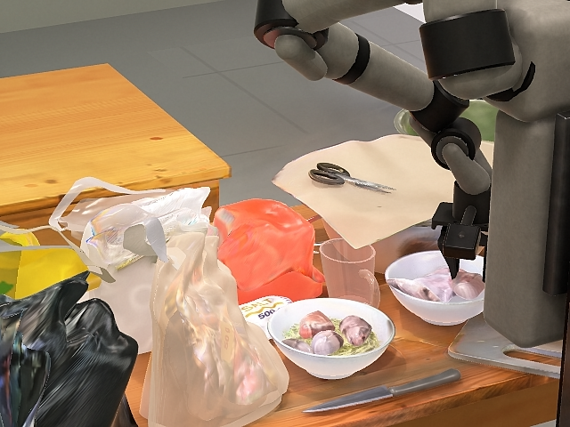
Q1. Estimate how far from the lens the kitchen knife at (445, 378) is. Measure in feet. Return JSON.
A1. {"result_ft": 8}

Q2. Camera distance of pixel (349, 404) in feet? Return JSON.
A2. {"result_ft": 8}

Q3. Find out if pixel (555, 45) is farther than 10 ft from the camera
Return JSON.
A3. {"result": false}

Q4. For pixel (128, 294) and pixel (319, 156), whose distance to the camera is larger? Return JSON.
A4. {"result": "pixel (319, 156)"}

Q5. Please determine how far apart pixel (349, 404) and pixel (128, 294) are. Measure in feet. Return JSON.
A5. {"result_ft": 1}

